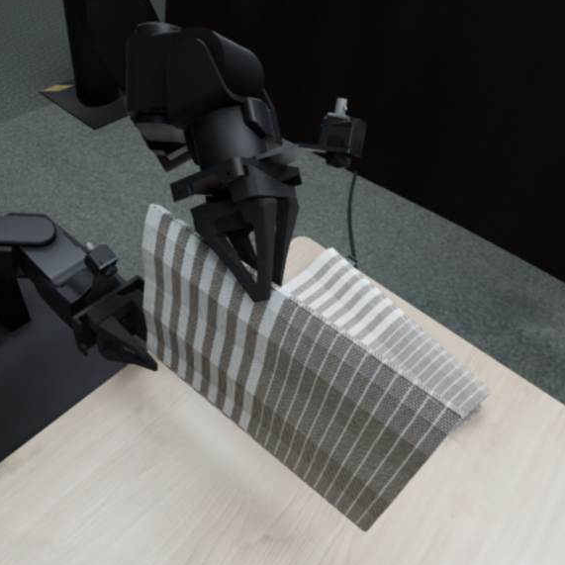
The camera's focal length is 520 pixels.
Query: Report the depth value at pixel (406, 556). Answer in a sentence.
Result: Pixel (406, 556) is at a depth of 0.56 m.
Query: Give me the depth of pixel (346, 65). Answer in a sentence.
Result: From the lens, pixel (346, 65) is about 1.94 m away.
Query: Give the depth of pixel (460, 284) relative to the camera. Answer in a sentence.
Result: The distance between the lens and pixel (460, 284) is 1.79 m.
